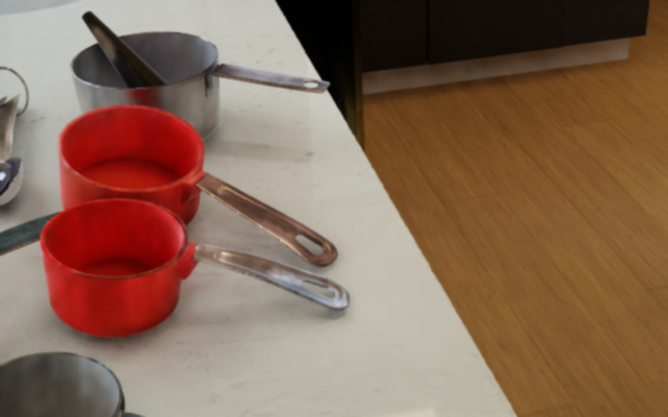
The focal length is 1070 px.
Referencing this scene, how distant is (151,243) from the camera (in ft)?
1.641

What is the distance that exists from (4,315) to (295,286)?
0.441 feet

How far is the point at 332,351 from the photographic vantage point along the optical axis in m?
0.454

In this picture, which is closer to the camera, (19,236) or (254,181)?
(19,236)

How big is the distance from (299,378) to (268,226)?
9.6 centimetres

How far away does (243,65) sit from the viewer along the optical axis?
0.727 m

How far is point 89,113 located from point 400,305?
0.195 metres

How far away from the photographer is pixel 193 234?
21.27 inches

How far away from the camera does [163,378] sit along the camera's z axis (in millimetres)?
442

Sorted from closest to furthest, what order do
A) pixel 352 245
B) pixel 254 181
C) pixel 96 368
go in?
pixel 96 368 < pixel 352 245 < pixel 254 181

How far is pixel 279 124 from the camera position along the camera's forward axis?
2.117ft

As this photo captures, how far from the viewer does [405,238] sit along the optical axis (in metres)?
0.529

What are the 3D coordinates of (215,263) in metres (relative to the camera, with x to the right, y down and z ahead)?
(-0.052, 0.024, 0.467)

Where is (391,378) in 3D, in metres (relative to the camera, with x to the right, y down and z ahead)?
(0.024, 0.070, 0.437)

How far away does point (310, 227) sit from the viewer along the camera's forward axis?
21.31 inches

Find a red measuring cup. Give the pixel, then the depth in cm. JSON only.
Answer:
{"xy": [98, 267], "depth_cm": 50.2}

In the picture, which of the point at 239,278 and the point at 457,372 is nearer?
the point at 457,372

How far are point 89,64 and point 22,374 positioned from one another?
11.40 inches
